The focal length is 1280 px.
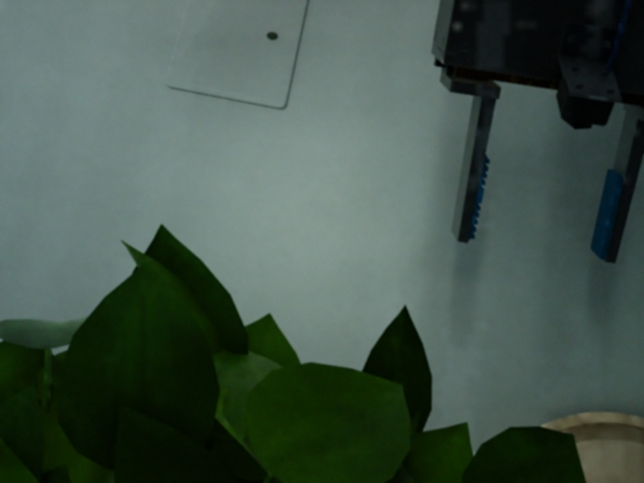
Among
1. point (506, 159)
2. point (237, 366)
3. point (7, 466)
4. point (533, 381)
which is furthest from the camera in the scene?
point (506, 159)

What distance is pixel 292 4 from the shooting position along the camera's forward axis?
0.855 metres

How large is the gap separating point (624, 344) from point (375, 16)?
27.5 cm

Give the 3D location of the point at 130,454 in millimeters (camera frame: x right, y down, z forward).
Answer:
(-56, 62, 376)

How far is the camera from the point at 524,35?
2.146ft

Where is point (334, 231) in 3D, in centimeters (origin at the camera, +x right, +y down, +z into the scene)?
(0.7, -0.6, 77.2)

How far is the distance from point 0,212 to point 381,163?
0.232m

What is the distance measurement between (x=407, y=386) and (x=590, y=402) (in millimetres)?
279

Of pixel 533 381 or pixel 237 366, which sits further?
pixel 533 381

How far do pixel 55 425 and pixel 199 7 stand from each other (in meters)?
0.454

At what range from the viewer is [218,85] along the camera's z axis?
2.672 feet

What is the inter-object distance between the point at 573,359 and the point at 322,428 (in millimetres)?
357

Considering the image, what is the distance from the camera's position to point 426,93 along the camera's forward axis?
83.2cm

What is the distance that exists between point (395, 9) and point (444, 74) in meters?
0.191

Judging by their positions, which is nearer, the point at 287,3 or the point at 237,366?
the point at 237,366

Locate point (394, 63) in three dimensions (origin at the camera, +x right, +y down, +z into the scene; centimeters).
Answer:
(4.7, -11.7, 84.1)

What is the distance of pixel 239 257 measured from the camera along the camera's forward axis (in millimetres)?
755

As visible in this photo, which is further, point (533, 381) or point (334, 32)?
point (334, 32)

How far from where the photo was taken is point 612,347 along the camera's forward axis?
0.753 metres

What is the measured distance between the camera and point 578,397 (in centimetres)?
73.5

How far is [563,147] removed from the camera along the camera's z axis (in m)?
0.823

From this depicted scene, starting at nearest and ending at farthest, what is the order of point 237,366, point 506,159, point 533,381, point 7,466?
point 7,466
point 237,366
point 533,381
point 506,159

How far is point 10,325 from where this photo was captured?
18.55 inches
